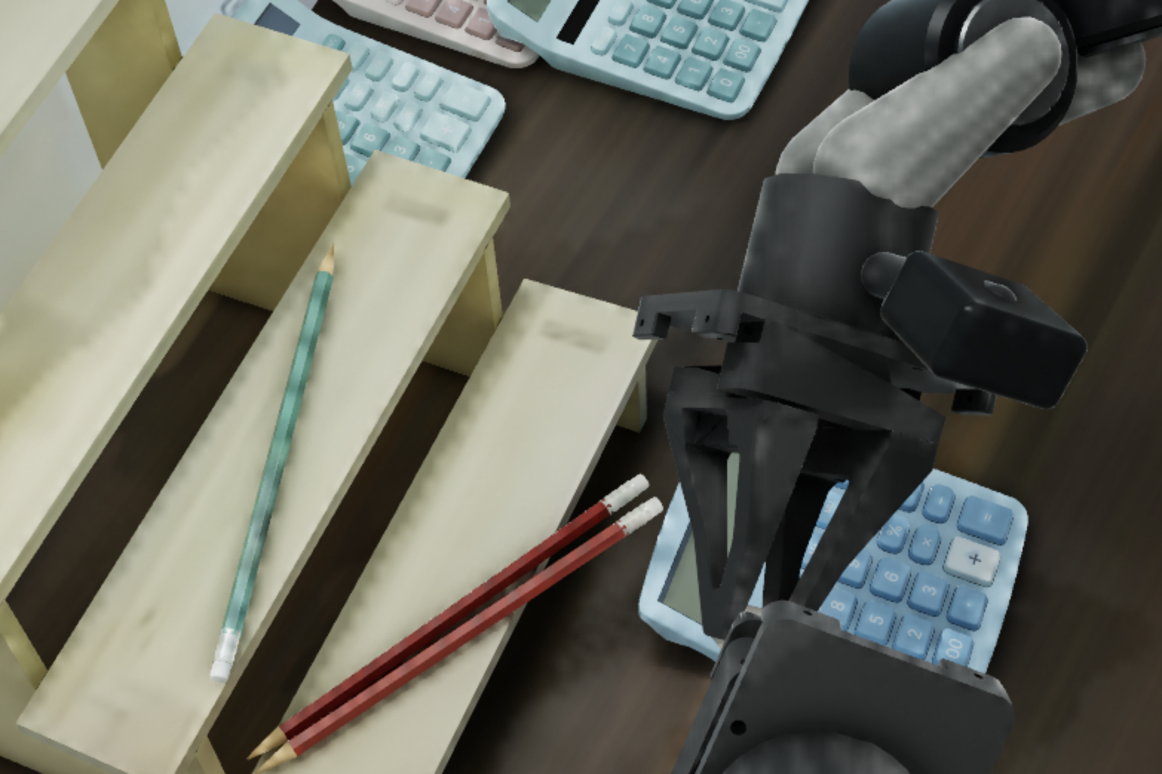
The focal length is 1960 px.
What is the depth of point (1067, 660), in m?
0.85
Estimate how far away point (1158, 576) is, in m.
0.87
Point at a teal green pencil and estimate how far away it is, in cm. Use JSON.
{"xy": [279, 450], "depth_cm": 79.9}
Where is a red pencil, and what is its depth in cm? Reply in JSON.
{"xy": [388, 688], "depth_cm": 80.1}
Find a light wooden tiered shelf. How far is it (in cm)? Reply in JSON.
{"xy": [123, 725], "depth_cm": 74.8}
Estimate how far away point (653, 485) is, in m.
0.92
